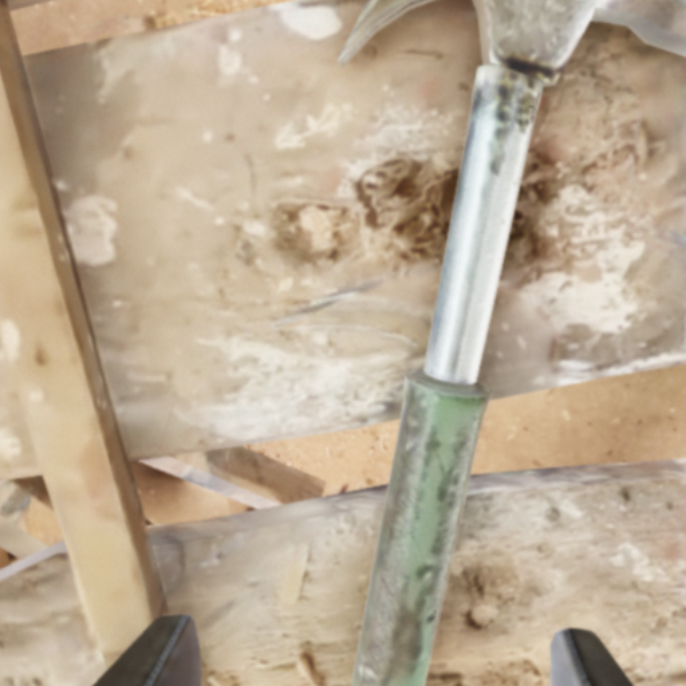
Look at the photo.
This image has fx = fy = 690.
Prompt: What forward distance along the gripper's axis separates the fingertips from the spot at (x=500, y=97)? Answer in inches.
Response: Around 6.2 inches

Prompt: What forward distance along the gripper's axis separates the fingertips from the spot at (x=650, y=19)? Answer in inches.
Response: Around 6.5 inches

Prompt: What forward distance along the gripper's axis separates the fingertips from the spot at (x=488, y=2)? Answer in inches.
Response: Around 6.4 inches

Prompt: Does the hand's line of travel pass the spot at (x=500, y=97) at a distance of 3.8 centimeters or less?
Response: No

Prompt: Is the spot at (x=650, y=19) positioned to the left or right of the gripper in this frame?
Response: Right

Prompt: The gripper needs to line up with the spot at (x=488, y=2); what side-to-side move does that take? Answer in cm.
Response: 2.7 centimeters to the right

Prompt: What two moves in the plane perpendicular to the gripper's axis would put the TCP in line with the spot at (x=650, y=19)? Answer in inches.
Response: 3.0 inches to the right; 2.7 inches up

